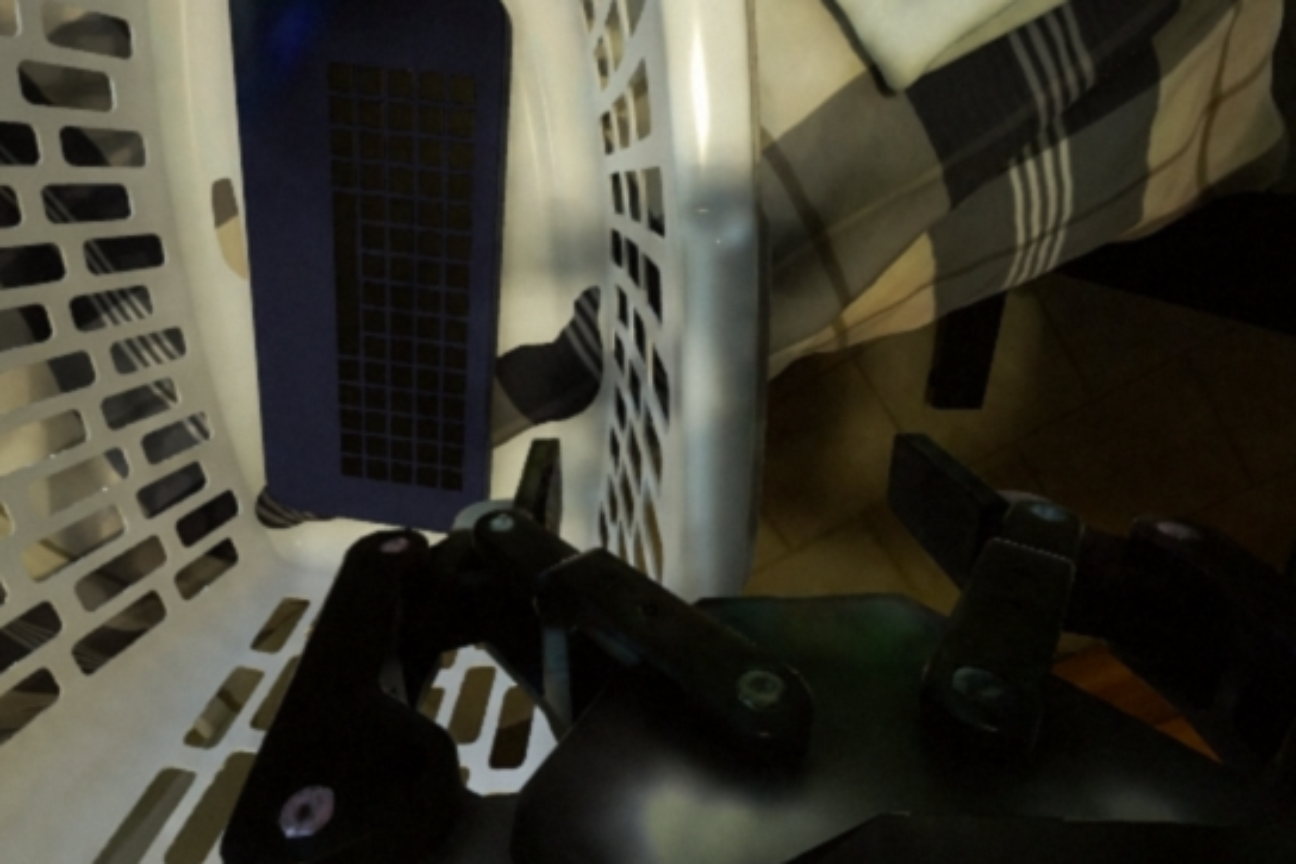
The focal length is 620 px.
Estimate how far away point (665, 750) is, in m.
0.071
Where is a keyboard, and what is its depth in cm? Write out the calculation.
Pixel: (382, 132)
Opposite edges: (245, 237), (502, 249)
Span in pixels = √((502 − 245)² + (249 − 237)²) = 257 px
Real span ≈ 17.4 cm
Depth = focal length × real span / span in pixels = 620 × 17.4 / 257 = 42.0 cm
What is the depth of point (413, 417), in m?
0.443
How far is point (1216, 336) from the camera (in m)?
1.056
